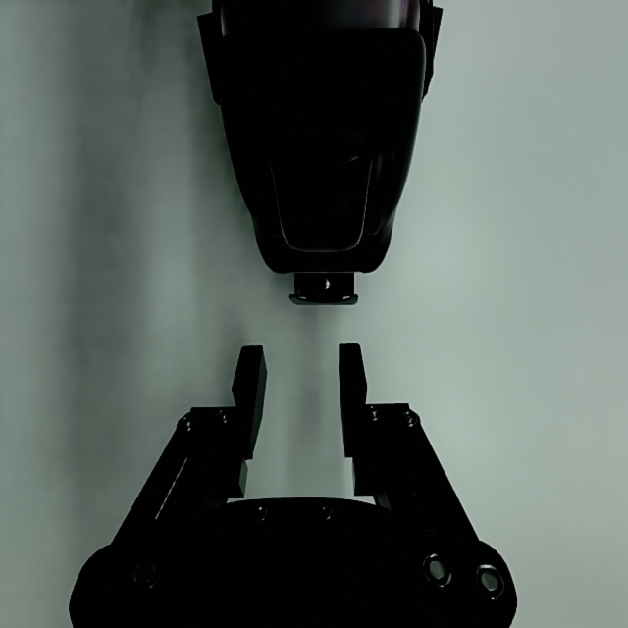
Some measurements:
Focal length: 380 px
Is the surface at (615, 322) located at the right of the gripper, in this picture? True or false?
true
Where does the surface at (234, 361) sit, left or right, with respect to the gripper?
left
What's the left-right separation from the fingertips to the surface at (623, 391)?
147 mm right
Project the fingertip-to-surface at (623, 391) vector onto the approach axis: how long is it?
around 16 mm
Tell me whether the jaws would still fall short of the surface at (615, 322) once pushed 74 mm along their axis. True or false?
false
